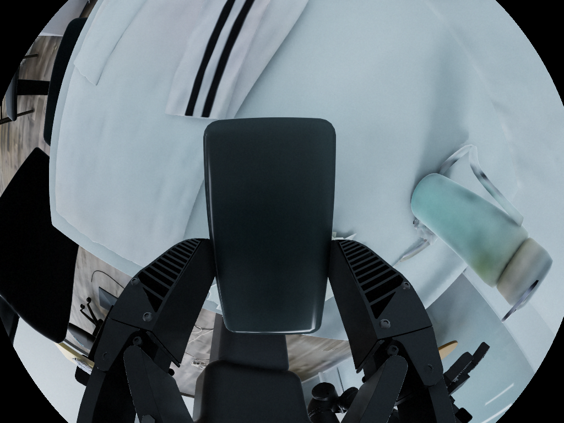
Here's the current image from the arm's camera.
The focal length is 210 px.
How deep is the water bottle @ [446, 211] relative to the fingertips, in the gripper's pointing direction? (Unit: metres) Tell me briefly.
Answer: Around 0.077 meters forward.
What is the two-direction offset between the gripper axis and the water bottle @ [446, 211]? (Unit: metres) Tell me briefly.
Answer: Shift 0.205 meters right and 0.018 meters down.
